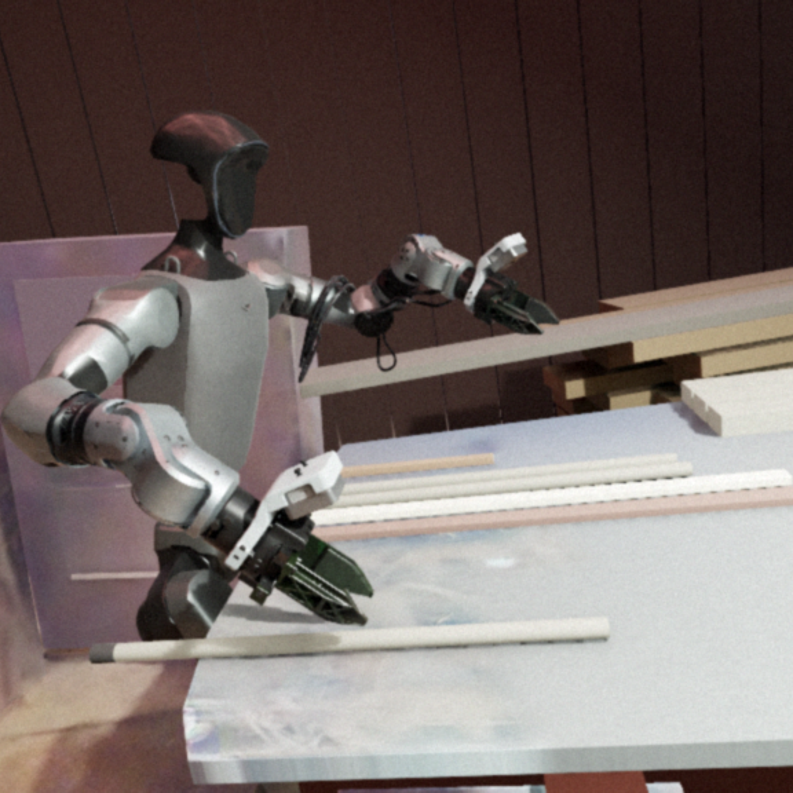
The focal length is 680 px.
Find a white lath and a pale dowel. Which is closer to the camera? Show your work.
White lath: at (556, 496), depth: about 74.4 cm
Pale dowel: at (421, 638), depth: about 53.7 cm
Compare the depths: 53.7 < 74.4
Closer to the camera: pale dowel
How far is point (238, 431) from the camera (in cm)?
94.7
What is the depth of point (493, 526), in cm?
71.7
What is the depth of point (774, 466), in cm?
75.5
